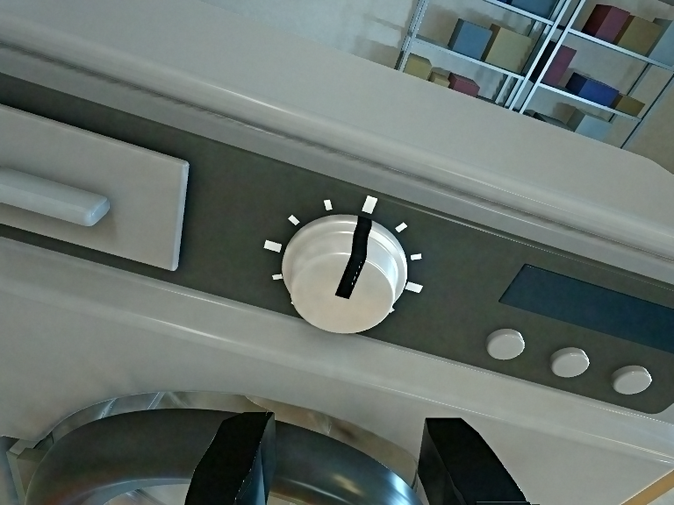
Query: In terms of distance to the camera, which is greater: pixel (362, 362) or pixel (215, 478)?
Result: Pixel (362, 362) is the more distant one.
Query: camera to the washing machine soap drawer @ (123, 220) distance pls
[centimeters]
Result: Close to 16.1cm.
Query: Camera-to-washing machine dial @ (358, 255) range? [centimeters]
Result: Its depth is about 14.5cm.
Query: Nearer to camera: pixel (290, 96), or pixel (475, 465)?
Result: Pixel (475, 465) is closer to the camera.
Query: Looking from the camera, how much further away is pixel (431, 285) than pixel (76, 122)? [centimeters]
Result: Pixel (431, 285) sits 2.9cm further back.
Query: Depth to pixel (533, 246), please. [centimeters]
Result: Close to 16.0cm.
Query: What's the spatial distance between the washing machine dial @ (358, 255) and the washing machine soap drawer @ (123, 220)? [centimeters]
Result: ~9.2cm
